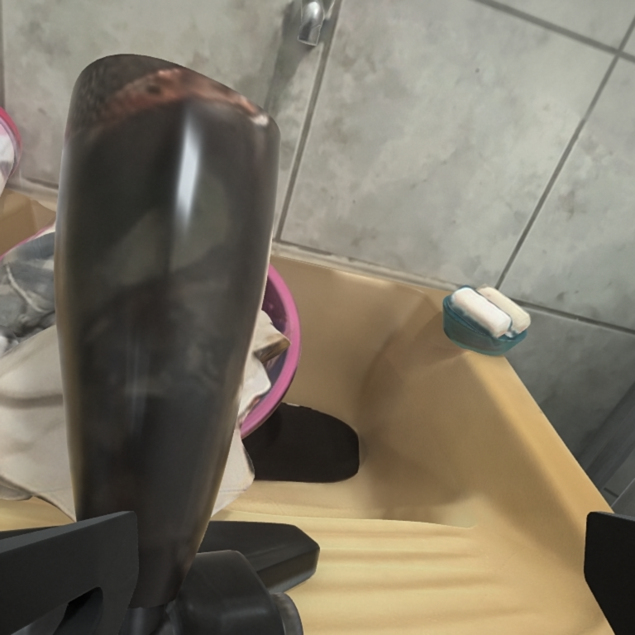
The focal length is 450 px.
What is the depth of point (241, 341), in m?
0.18
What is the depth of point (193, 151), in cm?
17.7
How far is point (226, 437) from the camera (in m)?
0.17
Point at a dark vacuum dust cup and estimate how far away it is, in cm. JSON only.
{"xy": [188, 174], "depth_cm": 17.4}
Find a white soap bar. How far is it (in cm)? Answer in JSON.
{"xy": [486, 314], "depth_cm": 47.9}
